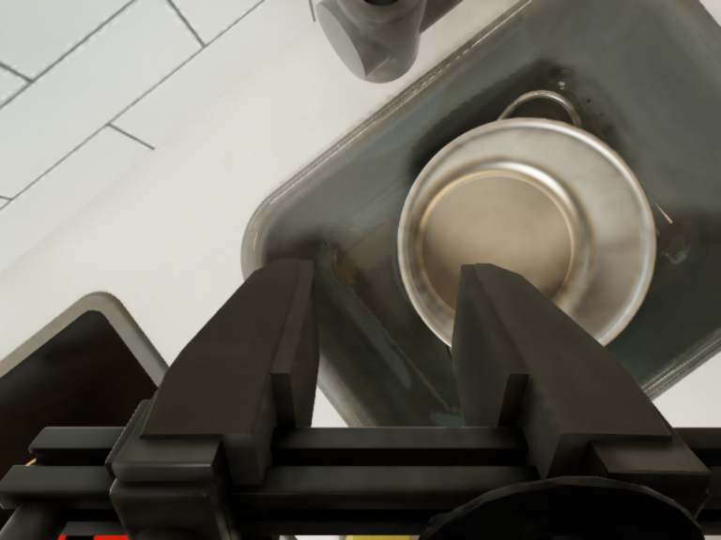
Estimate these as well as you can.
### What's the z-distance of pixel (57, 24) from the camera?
4.8 inches

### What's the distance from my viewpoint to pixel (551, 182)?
9.9 inches

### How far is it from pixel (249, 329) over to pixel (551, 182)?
9.3 inches

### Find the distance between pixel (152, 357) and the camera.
7.9 inches

